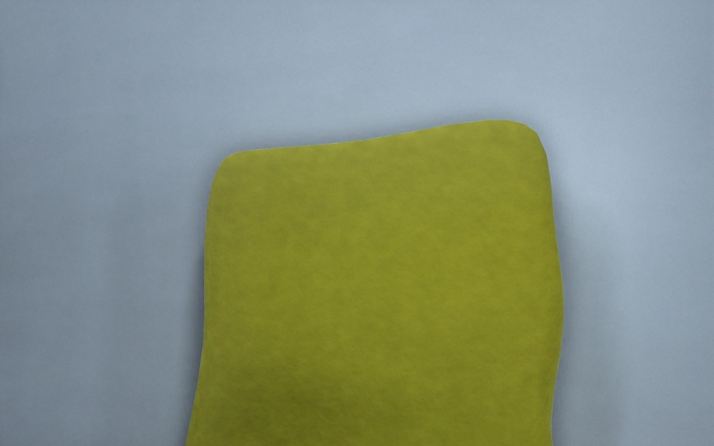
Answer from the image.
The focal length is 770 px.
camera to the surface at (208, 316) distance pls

The distance from the camera to the surface at (208, 316) is 119 mm.

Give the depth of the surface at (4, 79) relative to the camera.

The surface at (4, 79) has a depth from the camera of 154 mm.

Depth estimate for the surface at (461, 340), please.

The camera is separated from the surface at (461, 340) by 115 mm.

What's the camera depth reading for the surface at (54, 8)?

The surface at (54, 8) sits 158 mm from the camera.

